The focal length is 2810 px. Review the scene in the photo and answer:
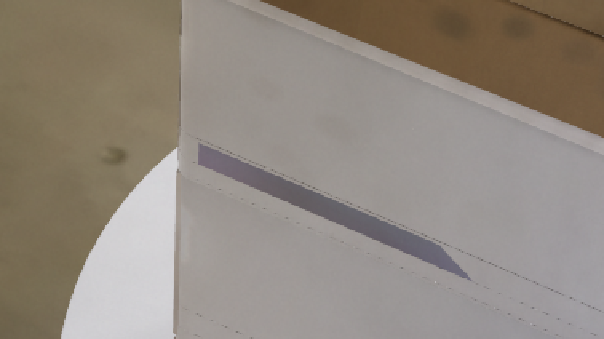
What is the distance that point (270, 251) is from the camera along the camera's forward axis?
2510 mm

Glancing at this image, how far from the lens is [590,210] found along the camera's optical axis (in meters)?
2.252

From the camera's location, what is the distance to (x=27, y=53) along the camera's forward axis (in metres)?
4.181

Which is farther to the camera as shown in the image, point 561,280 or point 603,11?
point 561,280

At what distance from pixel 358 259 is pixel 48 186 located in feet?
5.368

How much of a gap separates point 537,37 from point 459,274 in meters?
0.339

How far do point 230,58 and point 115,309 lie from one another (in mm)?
772

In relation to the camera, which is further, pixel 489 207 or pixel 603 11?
pixel 489 207

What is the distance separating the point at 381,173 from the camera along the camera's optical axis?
2.347m

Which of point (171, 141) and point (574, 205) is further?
point (171, 141)

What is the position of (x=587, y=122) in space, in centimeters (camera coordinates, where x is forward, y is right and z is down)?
(216.5, 22.0, -3.6)

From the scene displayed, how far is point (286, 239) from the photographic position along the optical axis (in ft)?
8.147

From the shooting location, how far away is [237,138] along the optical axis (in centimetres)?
240.7

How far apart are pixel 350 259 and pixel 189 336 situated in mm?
276

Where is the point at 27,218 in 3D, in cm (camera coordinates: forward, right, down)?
(400.3, -39.0, 6.9)

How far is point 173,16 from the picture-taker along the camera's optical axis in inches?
166.69

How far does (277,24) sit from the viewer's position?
2265 mm

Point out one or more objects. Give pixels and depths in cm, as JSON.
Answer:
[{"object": "brown cardboard box", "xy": [579, 61], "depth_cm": 212.1}]
